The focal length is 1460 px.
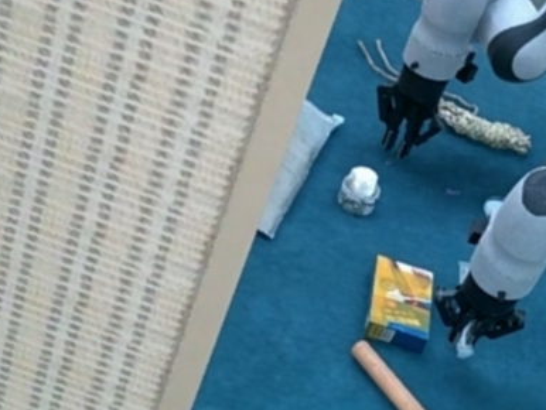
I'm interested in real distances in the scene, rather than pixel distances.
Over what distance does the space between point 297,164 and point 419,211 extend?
20.8 centimetres

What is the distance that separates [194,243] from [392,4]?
1457mm

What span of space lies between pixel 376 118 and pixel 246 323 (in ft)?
1.991

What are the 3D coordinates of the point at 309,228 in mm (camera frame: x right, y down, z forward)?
(54, 35, 2178)

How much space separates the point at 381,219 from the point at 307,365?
37.2cm

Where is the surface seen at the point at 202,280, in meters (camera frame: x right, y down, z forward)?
(-0.069, 0.075, 1.436)

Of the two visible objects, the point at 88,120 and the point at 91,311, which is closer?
the point at 88,120

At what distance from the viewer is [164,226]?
1.406 meters

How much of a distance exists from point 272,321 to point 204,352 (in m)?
0.518

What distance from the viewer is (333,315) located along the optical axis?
2.039 m

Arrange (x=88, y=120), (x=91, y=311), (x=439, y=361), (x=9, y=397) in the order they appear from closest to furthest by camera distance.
(x=88, y=120) → (x=91, y=311) → (x=9, y=397) → (x=439, y=361)

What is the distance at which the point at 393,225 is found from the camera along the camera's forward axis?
2.240m

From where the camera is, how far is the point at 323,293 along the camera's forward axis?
6.794 ft

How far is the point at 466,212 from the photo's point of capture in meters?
2.317

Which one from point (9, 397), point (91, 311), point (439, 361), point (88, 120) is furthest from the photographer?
point (439, 361)

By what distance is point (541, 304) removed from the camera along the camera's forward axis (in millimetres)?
2186

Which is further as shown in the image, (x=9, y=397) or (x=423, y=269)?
(x=423, y=269)

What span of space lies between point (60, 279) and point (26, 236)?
58 mm

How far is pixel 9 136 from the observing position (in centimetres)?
138.0

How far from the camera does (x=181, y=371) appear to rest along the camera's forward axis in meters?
1.503

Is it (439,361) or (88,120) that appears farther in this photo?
(439,361)

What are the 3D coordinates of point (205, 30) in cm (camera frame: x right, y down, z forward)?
(-5.8, -15.2, 127.2)

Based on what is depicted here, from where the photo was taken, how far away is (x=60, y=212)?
1.421 metres
